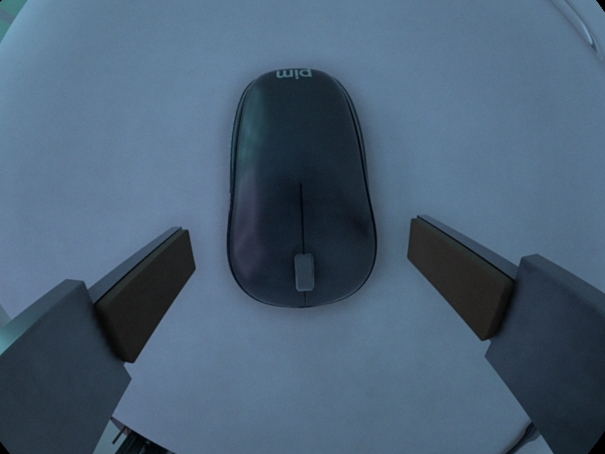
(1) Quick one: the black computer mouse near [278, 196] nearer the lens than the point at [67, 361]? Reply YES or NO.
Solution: NO
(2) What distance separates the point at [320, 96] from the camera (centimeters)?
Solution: 8.0cm
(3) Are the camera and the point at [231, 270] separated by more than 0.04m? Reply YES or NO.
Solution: YES
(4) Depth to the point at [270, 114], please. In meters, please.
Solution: 0.078m
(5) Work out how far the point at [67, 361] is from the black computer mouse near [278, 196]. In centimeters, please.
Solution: 7.0cm
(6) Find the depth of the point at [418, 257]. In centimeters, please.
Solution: 7.6cm
